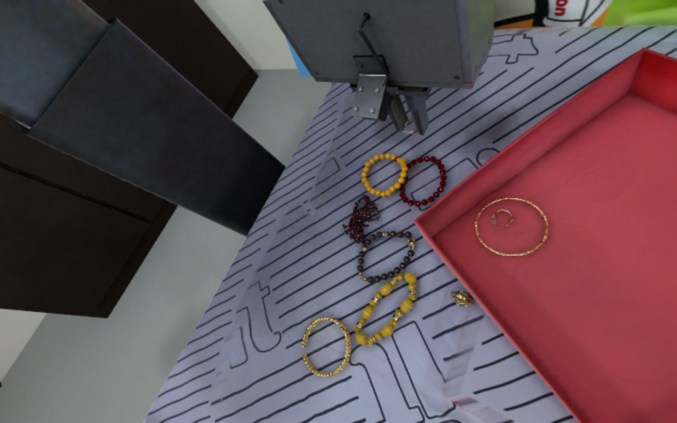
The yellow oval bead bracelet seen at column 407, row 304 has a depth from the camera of two hundred ninety millimetres.
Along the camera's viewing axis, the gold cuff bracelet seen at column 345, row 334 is three hundred six millimetres out.
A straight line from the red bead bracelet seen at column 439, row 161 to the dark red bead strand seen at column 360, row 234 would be one hundred twenty-nine millimetres long.
